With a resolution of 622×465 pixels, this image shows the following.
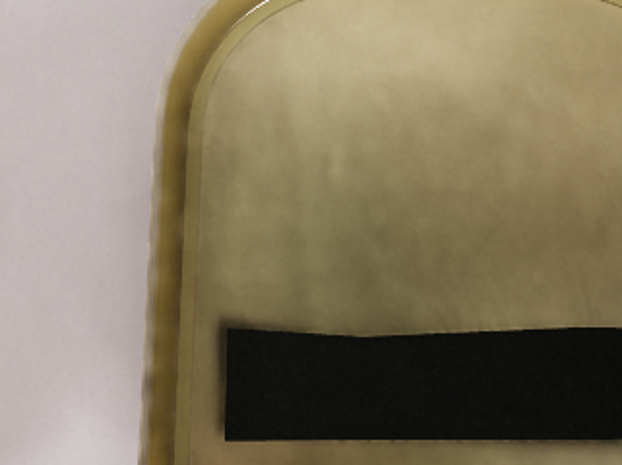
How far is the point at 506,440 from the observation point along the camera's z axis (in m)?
0.07

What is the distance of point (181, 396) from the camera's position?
69 mm

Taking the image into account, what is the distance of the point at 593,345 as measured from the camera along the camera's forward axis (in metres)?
0.07

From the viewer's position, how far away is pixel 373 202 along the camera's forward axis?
2.83 inches

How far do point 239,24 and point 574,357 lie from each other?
44mm

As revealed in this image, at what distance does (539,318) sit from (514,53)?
2.6 cm

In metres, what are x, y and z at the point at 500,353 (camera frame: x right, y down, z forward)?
(0.017, 0.011, 0.068)

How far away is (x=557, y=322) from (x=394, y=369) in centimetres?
1.5

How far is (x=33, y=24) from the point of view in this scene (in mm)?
135

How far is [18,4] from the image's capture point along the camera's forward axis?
0.445ft

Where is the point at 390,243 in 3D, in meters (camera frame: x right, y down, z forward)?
(0.007, 0.001, 0.071)

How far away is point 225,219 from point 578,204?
0.03 m

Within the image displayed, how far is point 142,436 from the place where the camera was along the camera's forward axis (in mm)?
65

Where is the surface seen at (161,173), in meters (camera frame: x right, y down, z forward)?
(-0.013, -0.005, 0.070)

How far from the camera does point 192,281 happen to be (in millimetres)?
71

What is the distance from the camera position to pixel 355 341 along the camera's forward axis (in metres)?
0.07

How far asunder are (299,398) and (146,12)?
0.09 meters
